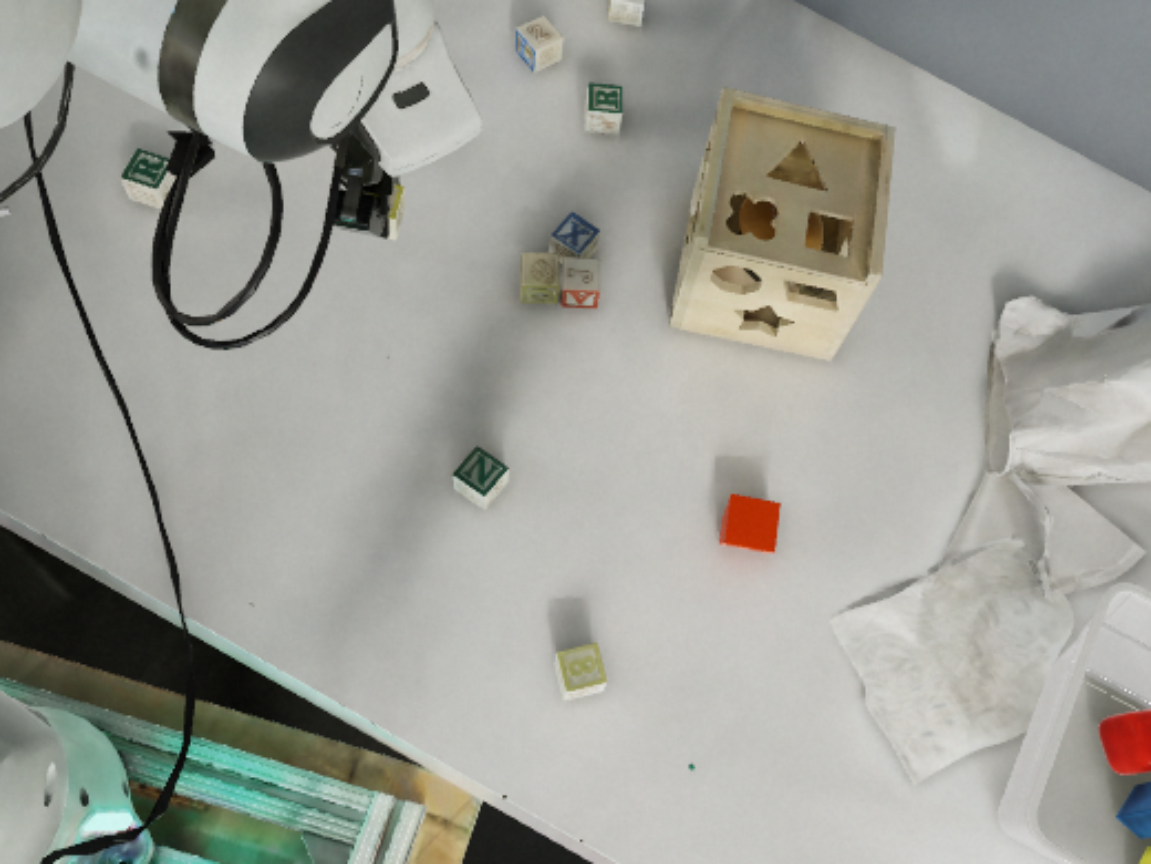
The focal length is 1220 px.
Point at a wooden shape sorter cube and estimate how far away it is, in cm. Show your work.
Location: (853, 196)
Endpoints: (763, 347), (814, 109)
Apparent span = √((814 − 763)² + (347 − 109)²) = 243 px
Actual span ≈ 19.5 cm
Distance from the camera = focal length × actual span / apparent span = 1220 × 19.5 / 243 = 97.9 cm
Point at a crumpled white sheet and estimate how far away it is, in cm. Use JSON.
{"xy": [924, 667], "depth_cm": 93.0}
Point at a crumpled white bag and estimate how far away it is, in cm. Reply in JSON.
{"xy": [1098, 384], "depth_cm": 99.4}
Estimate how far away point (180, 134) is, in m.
0.70
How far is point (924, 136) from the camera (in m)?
1.14
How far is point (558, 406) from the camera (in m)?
0.97
